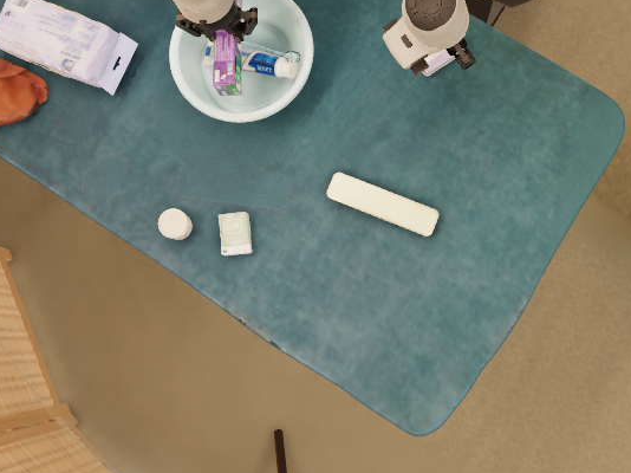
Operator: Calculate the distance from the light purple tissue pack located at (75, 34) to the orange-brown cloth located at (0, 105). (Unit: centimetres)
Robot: around 20 centimetres
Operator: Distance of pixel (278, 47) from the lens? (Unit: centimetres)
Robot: around 150 centimetres
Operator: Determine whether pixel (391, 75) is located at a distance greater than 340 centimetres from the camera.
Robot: no
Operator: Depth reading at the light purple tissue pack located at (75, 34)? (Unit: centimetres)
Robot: around 147 centimetres
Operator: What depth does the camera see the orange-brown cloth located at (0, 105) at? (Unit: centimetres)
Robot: around 151 centimetres
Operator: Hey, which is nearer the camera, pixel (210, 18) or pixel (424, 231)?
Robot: pixel (210, 18)
